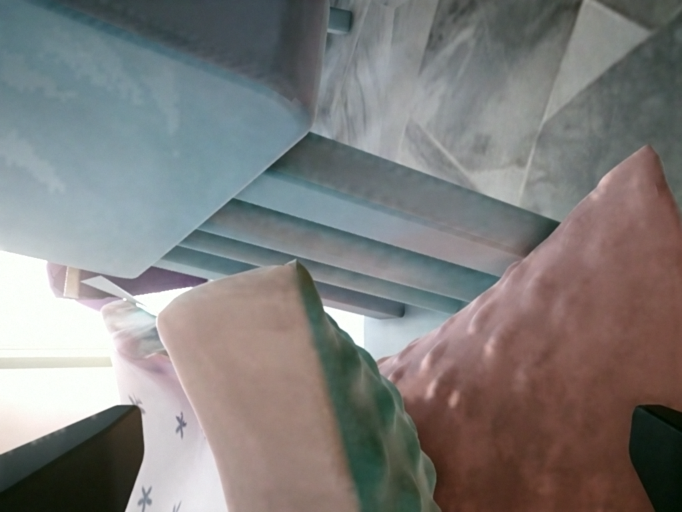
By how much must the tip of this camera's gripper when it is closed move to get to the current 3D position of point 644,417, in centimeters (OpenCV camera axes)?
(4.3, -0.5, -0.6)

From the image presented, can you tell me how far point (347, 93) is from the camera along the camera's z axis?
1.236 meters

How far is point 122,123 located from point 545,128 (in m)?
0.649

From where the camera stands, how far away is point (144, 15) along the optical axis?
0.375ft

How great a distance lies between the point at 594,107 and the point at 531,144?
9.7 centimetres

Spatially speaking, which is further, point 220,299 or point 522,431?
point 522,431

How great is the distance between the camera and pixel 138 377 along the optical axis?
398 mm

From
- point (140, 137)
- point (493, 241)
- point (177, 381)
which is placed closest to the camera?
point (140, 137)

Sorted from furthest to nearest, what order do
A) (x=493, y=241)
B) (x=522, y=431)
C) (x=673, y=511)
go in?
(x=493, y=241), (x=522, y=431), (x=673, y=511)

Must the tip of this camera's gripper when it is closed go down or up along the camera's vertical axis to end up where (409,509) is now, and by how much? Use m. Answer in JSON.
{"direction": "down", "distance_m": 0.029}

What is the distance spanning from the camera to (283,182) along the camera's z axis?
0.640 ft

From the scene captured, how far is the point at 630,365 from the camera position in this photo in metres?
0.173

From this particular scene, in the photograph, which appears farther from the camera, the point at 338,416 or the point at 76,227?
the point at 76,227

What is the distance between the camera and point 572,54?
687 mm

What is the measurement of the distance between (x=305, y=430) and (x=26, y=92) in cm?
10.7

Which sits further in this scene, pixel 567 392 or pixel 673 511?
pixel 567 392

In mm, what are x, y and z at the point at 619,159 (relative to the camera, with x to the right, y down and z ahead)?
(290, -101, 620)

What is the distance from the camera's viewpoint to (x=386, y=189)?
8.08 inches

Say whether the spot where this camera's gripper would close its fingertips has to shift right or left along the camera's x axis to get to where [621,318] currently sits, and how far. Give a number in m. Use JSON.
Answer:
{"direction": "right", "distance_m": 0.075}

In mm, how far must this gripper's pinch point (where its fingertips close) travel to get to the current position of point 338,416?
23

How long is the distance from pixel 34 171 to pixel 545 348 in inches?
7.32

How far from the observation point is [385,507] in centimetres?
13.7

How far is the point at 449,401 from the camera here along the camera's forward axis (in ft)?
0.697

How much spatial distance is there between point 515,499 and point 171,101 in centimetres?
14.8

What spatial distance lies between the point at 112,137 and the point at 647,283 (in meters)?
0.161

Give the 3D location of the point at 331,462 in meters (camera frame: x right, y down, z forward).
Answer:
(-0.002, 0.044, 0.128)

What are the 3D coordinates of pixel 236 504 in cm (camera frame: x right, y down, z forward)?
(-2.3, 5.5, 13.2)
